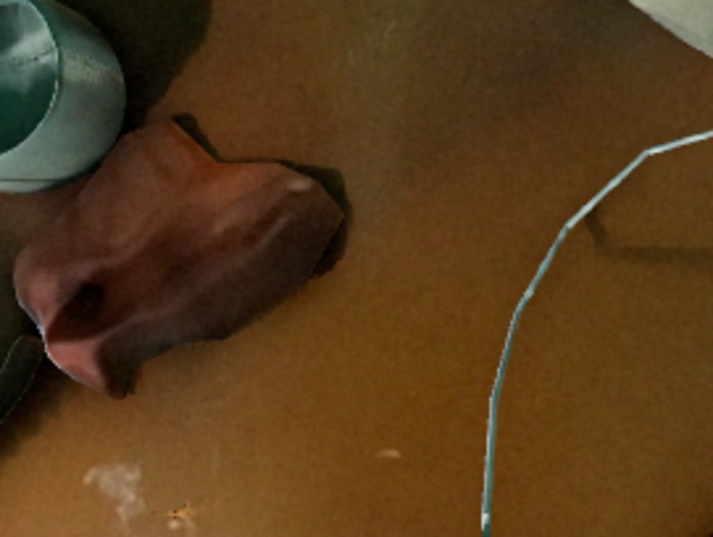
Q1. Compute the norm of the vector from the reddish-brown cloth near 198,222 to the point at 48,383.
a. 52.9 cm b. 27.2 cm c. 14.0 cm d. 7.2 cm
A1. d

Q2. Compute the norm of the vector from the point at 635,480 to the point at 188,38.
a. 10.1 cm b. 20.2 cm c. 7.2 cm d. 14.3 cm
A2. b

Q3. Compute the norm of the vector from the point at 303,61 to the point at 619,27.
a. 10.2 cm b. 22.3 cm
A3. a

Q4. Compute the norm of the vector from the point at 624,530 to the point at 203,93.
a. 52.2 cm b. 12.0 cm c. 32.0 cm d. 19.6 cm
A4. d

